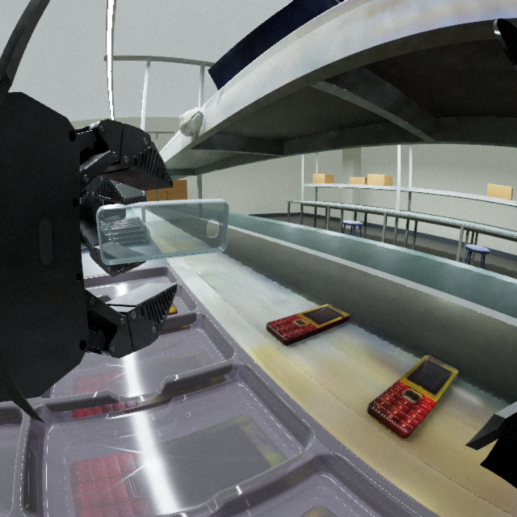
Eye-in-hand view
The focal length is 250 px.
Q1. To get my fingers lined up with the phone case seen at (x=128, y=229), which way and how far do I move sideways? No need to be exact.
A1. Should be 2 inches left.

Q2. Does the point at (x=102, y=191) appear on the right-hand side relative to the gripper?
A2. Nope

Q3. What planar move lines the claw up with the point at (x=369, y=326), no forward motion? No need to be exact.
A3. Go 10 inches right and 6 inches down.

Q4. How far ahead along the tool axis is the point at (x=102, y=191) from the TCP? No need to be exact.
A4. Around 1 inch forward.

